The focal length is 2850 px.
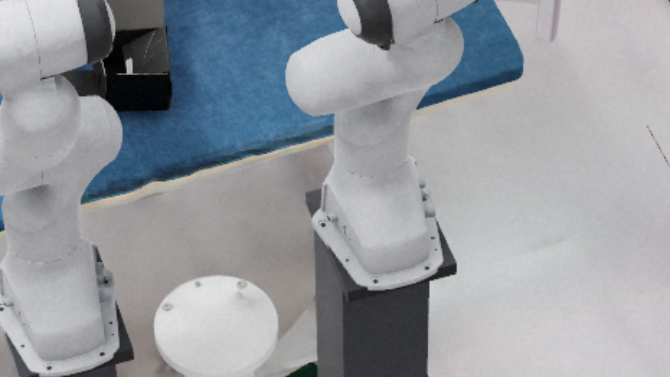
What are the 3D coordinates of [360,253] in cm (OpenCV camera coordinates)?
(3.8, 9.7, 422.4)

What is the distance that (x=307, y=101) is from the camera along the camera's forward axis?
4014 mm

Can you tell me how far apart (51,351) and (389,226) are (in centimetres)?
53.0

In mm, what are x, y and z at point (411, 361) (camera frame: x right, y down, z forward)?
(120, 274, 4531)

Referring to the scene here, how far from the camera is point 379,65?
3.861 metres

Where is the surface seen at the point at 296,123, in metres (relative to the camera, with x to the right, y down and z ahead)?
(-0.061, -0.103, 4.464)

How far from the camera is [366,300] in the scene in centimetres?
437.1

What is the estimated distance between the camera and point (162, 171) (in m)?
4.412

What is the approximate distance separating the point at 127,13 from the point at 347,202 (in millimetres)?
531

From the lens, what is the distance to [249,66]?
454.2 centimetres

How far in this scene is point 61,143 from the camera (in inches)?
146.96

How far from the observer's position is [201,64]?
4547 millimetres

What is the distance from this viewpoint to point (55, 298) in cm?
410.3

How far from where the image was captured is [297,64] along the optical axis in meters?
4.013
